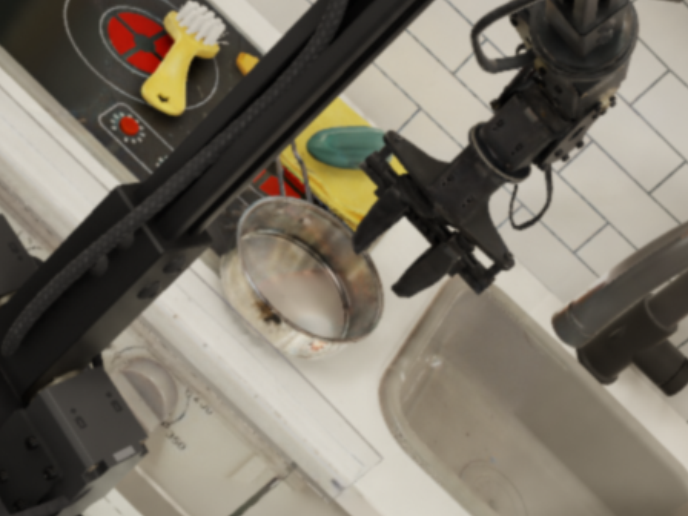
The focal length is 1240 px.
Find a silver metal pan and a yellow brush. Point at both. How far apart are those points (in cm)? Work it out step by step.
Silver metal pan: at (301, 261), depth ~ 74.3 cm
Yellow brush: at (186, 31), depth ~ 79.2 cm
Gap in the image plane ~ 16.1 cm
Depth gap = 79.2 - 74.3 = 4.9 cm
Distance = sqrt(gap in the image plane**2 + depth gap**2) = sqrt(16.1**2 + 4.9**2) = 16.8 cm
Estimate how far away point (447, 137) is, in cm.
88.2
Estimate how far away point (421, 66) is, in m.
0.867
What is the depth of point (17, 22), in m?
0.729
